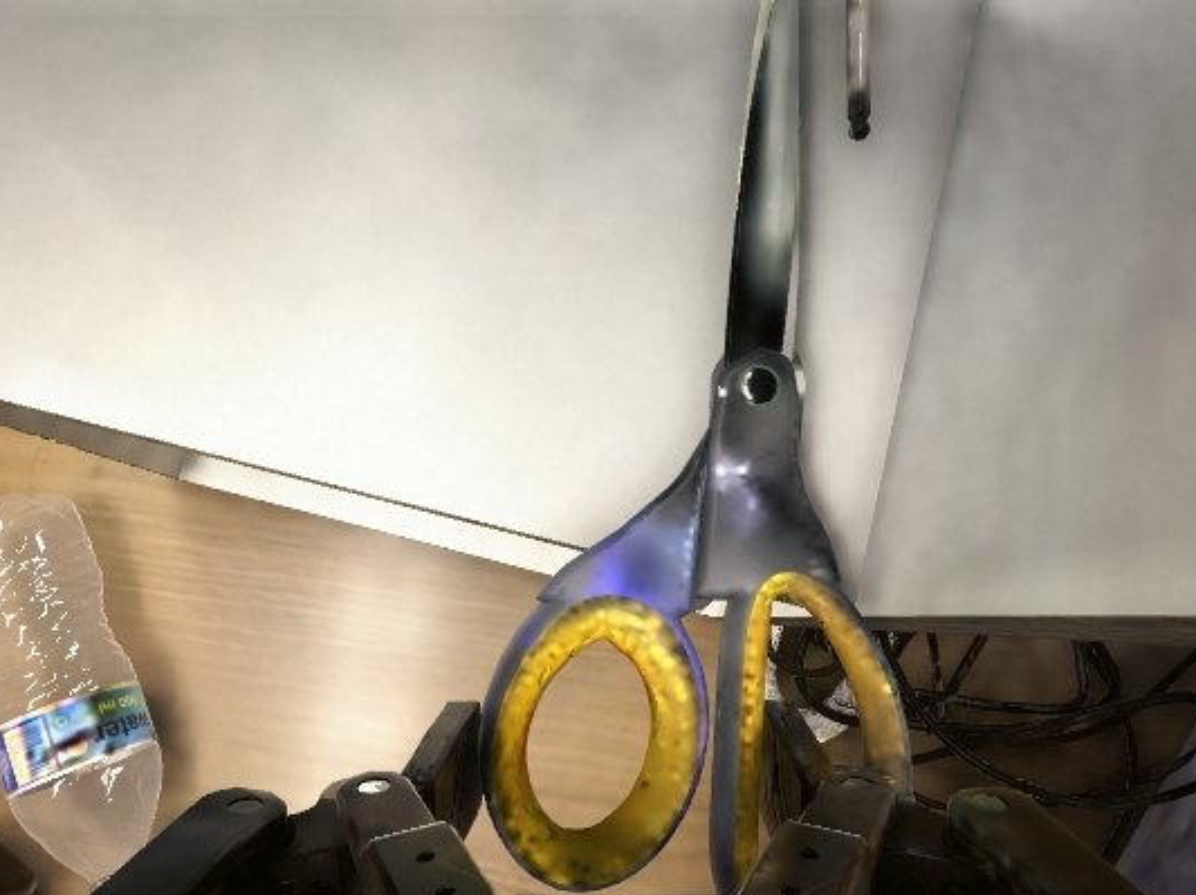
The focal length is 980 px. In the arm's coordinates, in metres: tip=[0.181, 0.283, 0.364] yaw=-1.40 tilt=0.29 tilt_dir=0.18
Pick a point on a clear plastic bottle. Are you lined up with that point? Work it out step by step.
Clear plastic bottle: at (102, 779)
Spot straight below the gripper: (619, 666)
Error right in the picture ≈ -0.235 m
Error up in the picture ≈ -0.048 m
Picture right, in the arm's axes = (cos(yaw), sin(yaw)) = (cos(-1.40), sin(-1.40)) = (0.170, -0.985)
Picture up, in the arm's axes = (-sin(yaw), cos(yaw)) = (0.985, 0.170)
Move = error right * picture right + error up * picture up = -0.235 * (0.170, -0.985) + (-0.048) * (0.985, 0.170) = (-0.087, 0.223) m
Goal = tip + move = (0.181, 0.283) + (-0.087, 0.223) = (0.094, 0.506) m
Length of the move = sqrt((-0.087)^2 + 0.223^2) = 0.239 m
Lined up (within 0.02 m)? 0.239 >= 0.02, so no
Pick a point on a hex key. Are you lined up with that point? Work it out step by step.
Hex key: at (860, 84)
Spot straight below the gripper: (619, 666)
Error right in the picture ≈ 0.053 m
Error up in the picture ≈ 0.141 m
Picture right, in the arm's axes = (cos(yaw), sin(yaw)) = (cos(-1.40), sin(-1.40)) = (0.170, -0.985)
Picture up, in the arm's axes = (-sin(yaw), cos(yaw)) = (0.985, 0.170)
Move = error right * picture right + error up * picture up = 0.053 * (0.170, -0.985) + 0.141 * (0.985, 0.170) = (0.148, -0.028) m
Goal = tip + move = (0.181, 0.283) + (0.148, -0.028) = (0.329, 0.255) m
Length of the move = sqrt(0.148^2 + (-0.028)^2) = 0.151 m
Lined up (within 0.02 m)? 0.151 >= 0.02, so no
